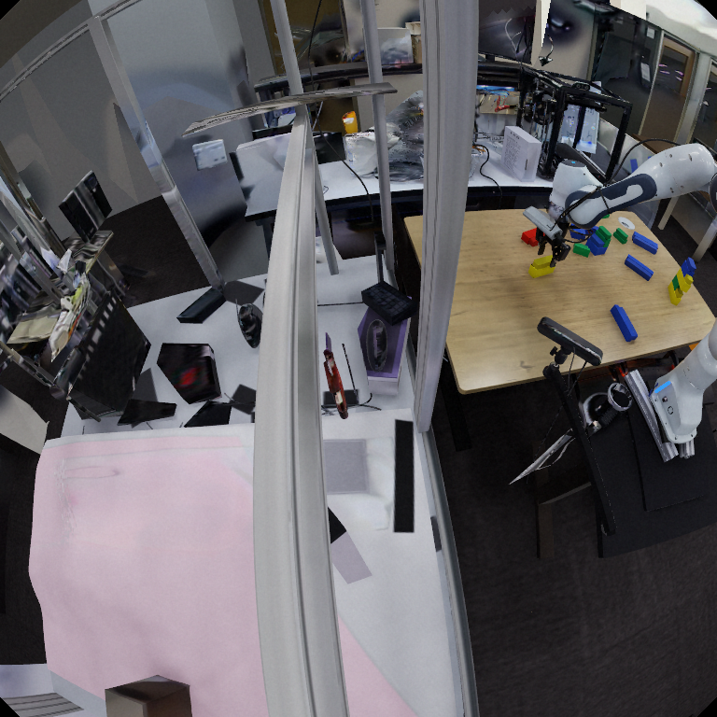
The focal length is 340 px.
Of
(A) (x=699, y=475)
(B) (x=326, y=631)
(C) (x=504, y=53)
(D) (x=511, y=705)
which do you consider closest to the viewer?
(B) (x=326, y=631)

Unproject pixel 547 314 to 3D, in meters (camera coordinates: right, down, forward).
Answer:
(0.575, -0.135, 0.920)

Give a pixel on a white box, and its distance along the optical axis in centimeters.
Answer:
[516, 146], 119.1 centimeters

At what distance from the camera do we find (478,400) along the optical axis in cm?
162.8

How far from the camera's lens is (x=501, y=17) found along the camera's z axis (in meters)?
0.976

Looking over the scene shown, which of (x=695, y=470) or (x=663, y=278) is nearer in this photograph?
(x=695, y=470)

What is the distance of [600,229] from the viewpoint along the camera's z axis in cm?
99.0

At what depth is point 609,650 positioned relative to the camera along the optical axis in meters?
0.834

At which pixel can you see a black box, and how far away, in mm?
(378, 300), 952 mm

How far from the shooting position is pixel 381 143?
836 millimetres

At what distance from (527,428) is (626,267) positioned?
893 mm

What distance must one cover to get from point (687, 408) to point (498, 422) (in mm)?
978

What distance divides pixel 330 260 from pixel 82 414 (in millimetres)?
1106

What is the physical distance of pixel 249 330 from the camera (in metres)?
1.002

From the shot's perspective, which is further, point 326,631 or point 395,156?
point 395,156

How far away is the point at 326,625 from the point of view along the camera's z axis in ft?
0.828

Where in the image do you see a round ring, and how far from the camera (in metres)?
(616,406), 0.765 metres

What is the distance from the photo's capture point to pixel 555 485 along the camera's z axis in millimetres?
1128

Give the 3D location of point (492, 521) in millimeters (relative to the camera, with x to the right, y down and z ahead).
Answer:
(592, 719, 1304)

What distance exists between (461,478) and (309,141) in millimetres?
1440
